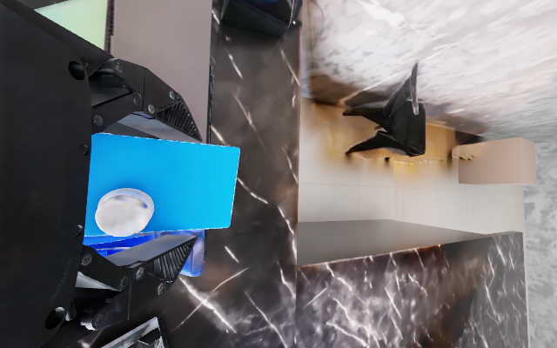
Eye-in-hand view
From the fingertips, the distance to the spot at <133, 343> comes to 33.4 cm.
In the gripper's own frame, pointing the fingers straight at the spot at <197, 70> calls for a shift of 1.6 cm to the left and 13.3 cm up.
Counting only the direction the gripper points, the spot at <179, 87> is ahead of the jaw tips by 2.3 cm.
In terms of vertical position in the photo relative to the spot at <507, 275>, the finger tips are further up.
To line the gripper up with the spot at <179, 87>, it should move 2.5 cm to the left and 10.3 cm up.
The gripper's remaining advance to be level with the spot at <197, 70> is 4.5 cm.
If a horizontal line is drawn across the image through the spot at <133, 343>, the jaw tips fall above it.
